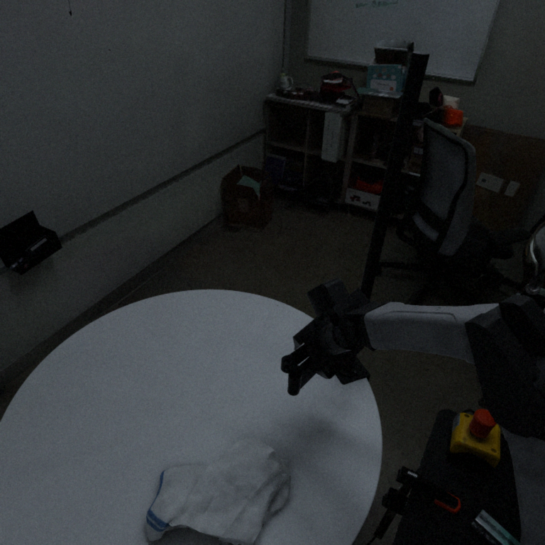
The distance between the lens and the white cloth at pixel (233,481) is 32.1 in.
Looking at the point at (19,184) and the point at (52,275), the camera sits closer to the point at (19,184).
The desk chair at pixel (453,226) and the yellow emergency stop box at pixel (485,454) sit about 59.4 in from each other.
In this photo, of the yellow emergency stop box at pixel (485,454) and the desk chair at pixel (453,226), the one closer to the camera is the yellow emergency stop box.
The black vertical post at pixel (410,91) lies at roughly 26.8 in from the camera.
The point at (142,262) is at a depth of 96.1 in.
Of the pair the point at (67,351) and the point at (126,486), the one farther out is the point at (67,351).
